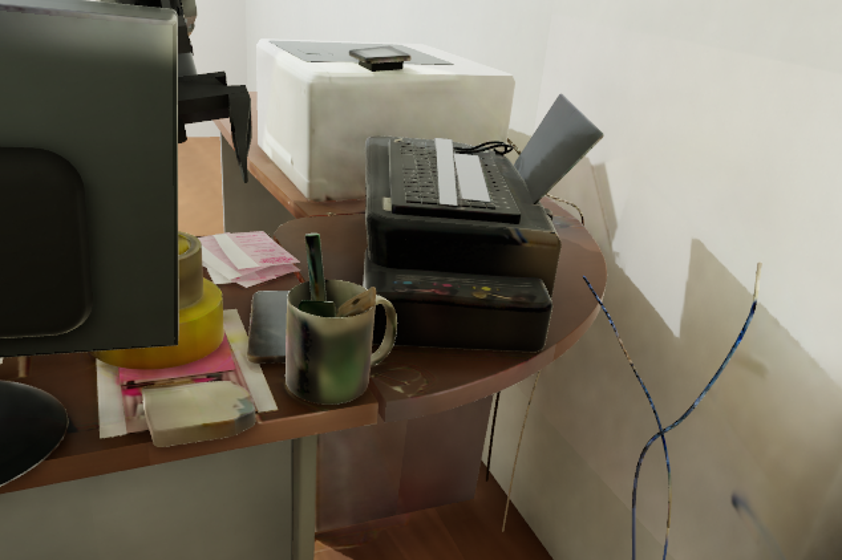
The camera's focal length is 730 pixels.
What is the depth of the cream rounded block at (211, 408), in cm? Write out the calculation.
Physical size ≈ 8.9 cm
Endpoints: (146, 418), (253, 402)
Apparent size = √((253 - 146)² + (418 - 402)²) = 108 px
Distance from the camera = focal length · physical size / apparent size = 730 · 8.9 / 108 = 60.2 cm
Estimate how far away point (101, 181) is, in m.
0.528
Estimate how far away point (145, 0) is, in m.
0.716
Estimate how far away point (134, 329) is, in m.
0.601
